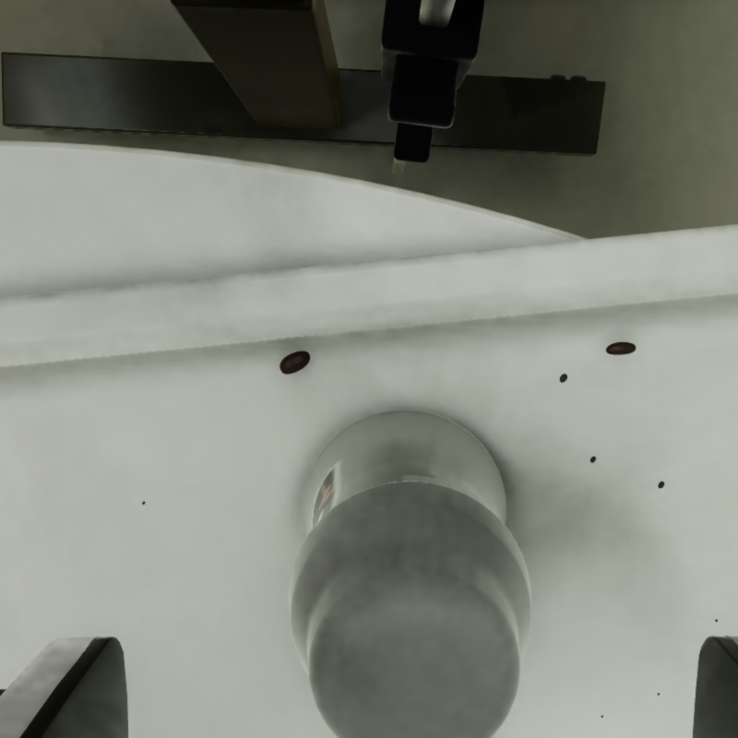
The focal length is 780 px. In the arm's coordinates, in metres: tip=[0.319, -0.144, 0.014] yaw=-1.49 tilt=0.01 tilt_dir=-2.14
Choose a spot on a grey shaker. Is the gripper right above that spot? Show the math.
Grey shaker: pixel (423, 612)
Where the gripper would land: (408, 661)
Offset right in the picture ≈ 0.002 m
Offset up in the picture ≈ 0.006 m
Picture right, in the arm's axes = (cos(yaw), sin(yaw)) = (cos(-1.49), sin(-1.49)) = (0.081, -0.997)
Picture up, in the arm's axes = (-sin(yaw), cos(yaw)) = (0.997, 0.081)
Move = offset right × picture right + offset up × picture up = 0.002 × (0.081, -0.997) + 0.006 × (0.997, 0.081) = (0.006, -0.002) m
Target = tip + move = (0.319, -0.144) + (0.006, -0.002) = (0.325, -0.146) m
Distance to move = √(0.006² + (-0.002)²) = 0.006 m
Lined up (within 0.02 m)? 0.006 < 0.02, so yes
